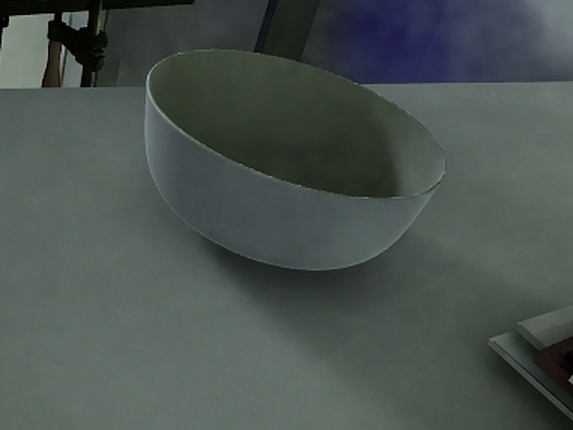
Depth estimate for the spot at pixel (274, 72), please. Use a full sentence. Answer: Along the camera's viewing axis, the spot at pixel (274, 72) is 47.0 cm out.
Which sits closer to the camera, the spot at pixel (385, 235) or the spot at pixel (364, 139), in this frame? Use a full sentence. Answer: From the camera's viewpoint, the closer of the spot at pixel (385, 235) and the spot at pixel (364, 139) is the spot at pixel (385, 235).
how far away is the white bowl at (297, 139) from the camera in this shot
Use a full sentence. Answer: From the viewpoint of this photo, the white bowl at (297, 139) is 48.2 cm away.
Please verify whether the lens is less than 20 cm from the spot at pixel (348, 263). Answer: No.
Between the spot at pixel (479, 69) and the spot at pixel (239, 178), what's closest to the camera? Use a full sentence. Answer: Of the two, the spot at pixel (479, 69) and the spot at pixel (239, 178), the one nearest the camera is the spot at pixel (239, 178).
